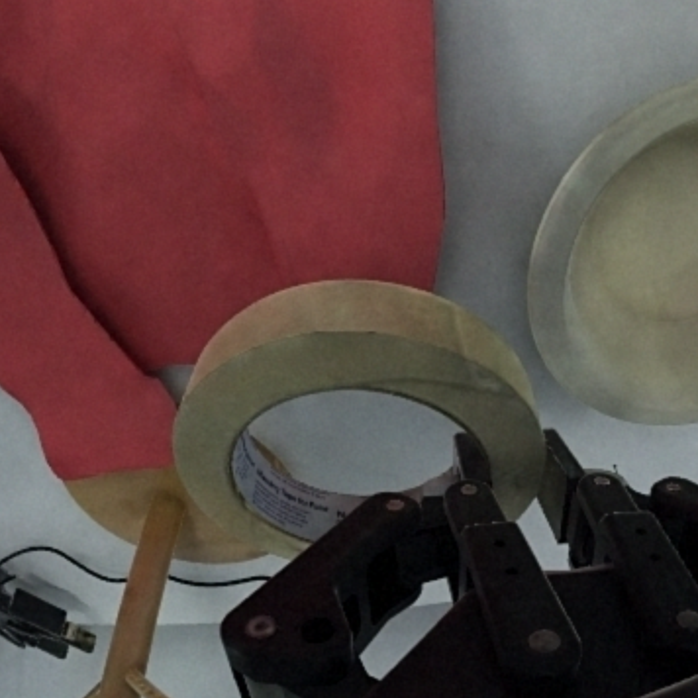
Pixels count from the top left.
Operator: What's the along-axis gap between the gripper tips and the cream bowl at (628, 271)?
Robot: The remaining forward travel before the fingers are even with the cream bowl at (628, 271) is 61 mm.
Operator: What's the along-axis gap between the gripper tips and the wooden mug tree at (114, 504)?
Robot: The remaining forward travel before the fingers are even with the wooden mug tree at (114, 504) is 119 mm.
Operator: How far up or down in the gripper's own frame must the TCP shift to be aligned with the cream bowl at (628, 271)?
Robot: The up/down move of the end effector in its own frame that lines it up with the cream bowl at (628, 271) is 58 mm up.
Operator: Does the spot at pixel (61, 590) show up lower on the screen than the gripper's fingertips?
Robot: Yes.
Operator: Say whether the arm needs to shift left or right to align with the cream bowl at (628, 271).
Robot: In the photo, the cream bowl at (628, 271) is found to the right of the gripper.
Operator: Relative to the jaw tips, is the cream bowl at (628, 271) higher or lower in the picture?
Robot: In the picture, the cream bowl at (628, 271) appears higher than the jaw tips.
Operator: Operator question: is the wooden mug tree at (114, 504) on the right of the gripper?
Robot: no
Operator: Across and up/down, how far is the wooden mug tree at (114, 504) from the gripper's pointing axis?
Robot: The in-plane displacement from the gripper axis to the wooden mug tree at (114, 504) amounts to 224 mm left and 90 mm down.
